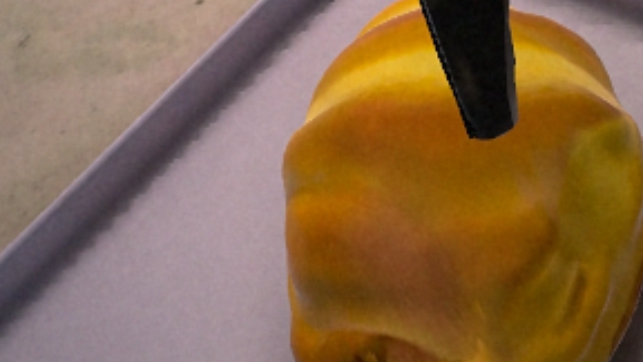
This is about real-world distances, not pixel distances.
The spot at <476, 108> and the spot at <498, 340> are 0.059 m apart.
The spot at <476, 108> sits 0.079 m from the camera.
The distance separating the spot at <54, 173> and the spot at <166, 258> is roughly 0.053 m.
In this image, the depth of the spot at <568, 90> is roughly 0.135 m.
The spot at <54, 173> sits 0.229 m from the camera.
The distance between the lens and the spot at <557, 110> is 0.131 m.
